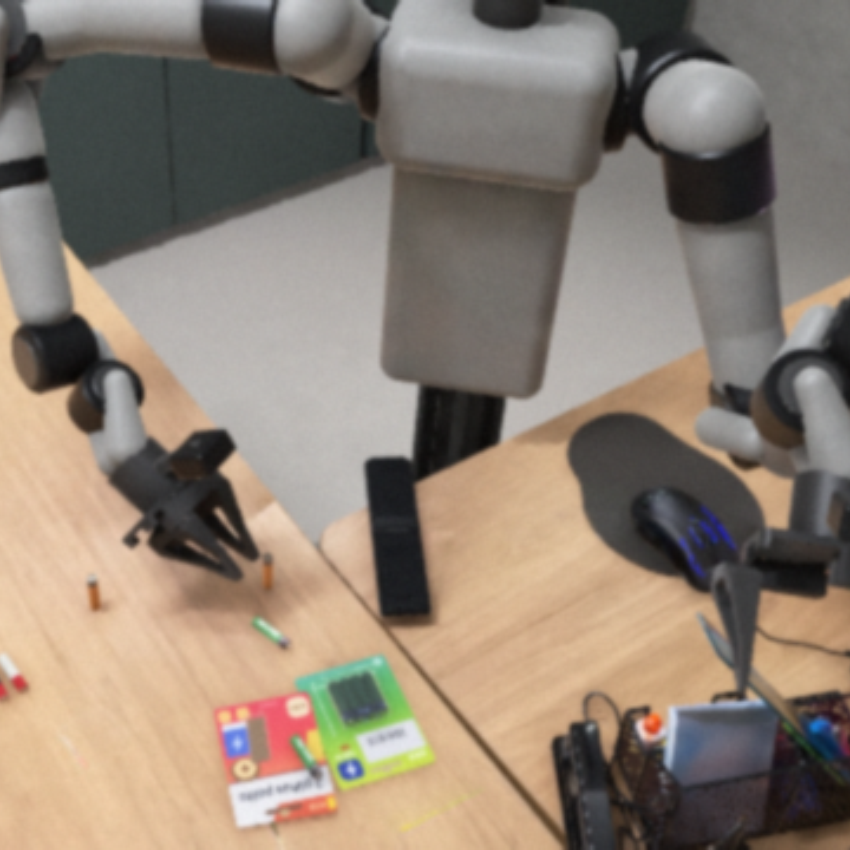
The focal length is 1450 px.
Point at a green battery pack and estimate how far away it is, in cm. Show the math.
Pixel: (364, 747)
Edge pixels: (321, 738), (408, 701)
Span in the image = sqrt((408 - 321)**2 + (738 - 701)**2) = 95 px
Actual span ~ 8.7 cm
Distance from the camera = focal length * actual span / span in the image = 1450 * 8.7 / 95 = 132.8 cm
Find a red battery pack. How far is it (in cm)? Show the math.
Pixel: (275, 785)
Edge pixels: (226, 769), (323, 750)
Span in the image = sqrt((323 - 226)**2 + (769 - 750)**2) = 99 px
Actual span ~ 8.5 cm
Distance from the camera = focal length * actual span / span in the image = 1450 * 8.5 / 99 = 124.5 cm
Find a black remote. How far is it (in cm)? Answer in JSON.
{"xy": [395, 518], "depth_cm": 143.5}
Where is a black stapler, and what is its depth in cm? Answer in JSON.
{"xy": [572, 749], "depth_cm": 121.3}
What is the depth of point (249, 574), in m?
1.401
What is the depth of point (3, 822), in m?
1.204
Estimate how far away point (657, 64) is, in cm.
119.6
